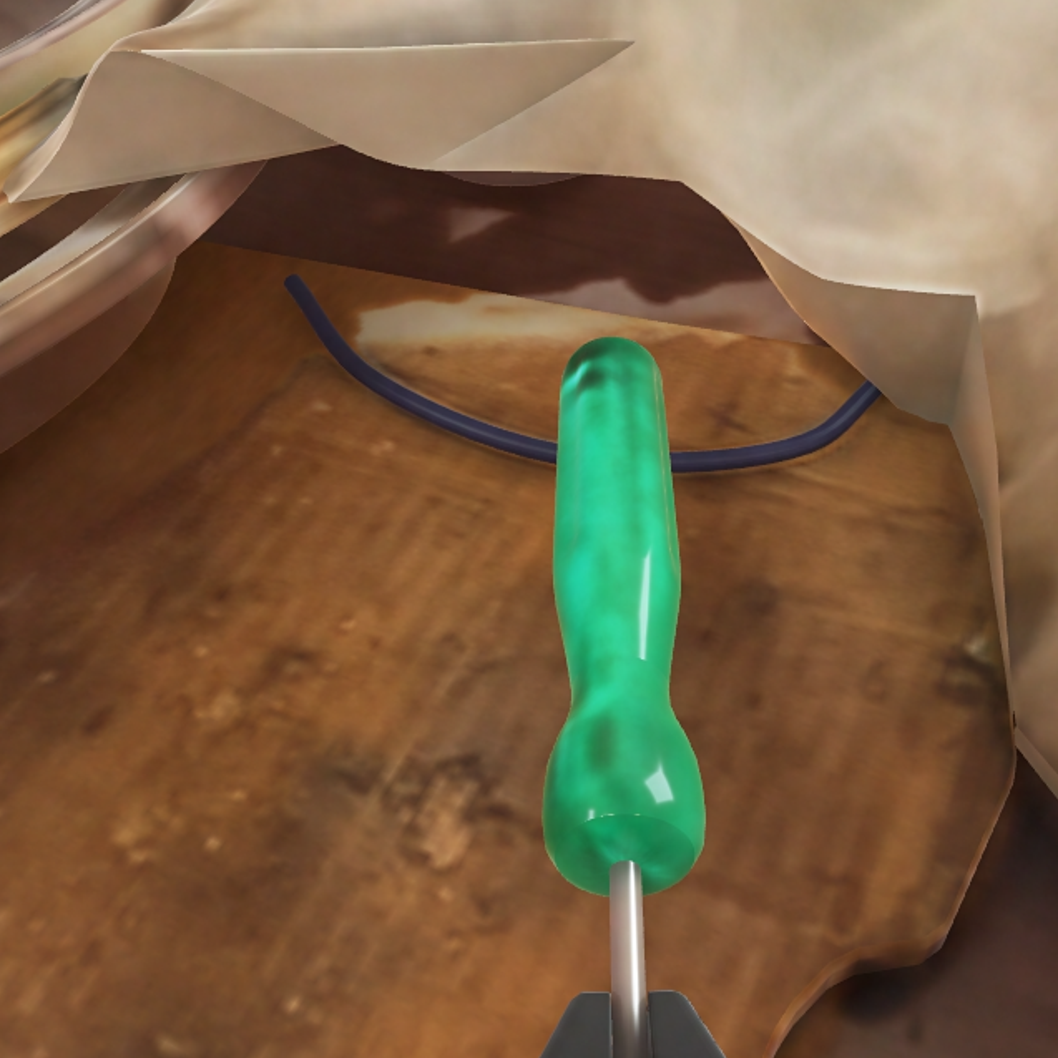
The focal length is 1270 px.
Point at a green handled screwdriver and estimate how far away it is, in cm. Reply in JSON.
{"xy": [628, 573], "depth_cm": 14.1}
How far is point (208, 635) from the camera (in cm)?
20.7
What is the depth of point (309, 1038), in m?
0.165
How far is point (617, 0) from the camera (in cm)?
17.6
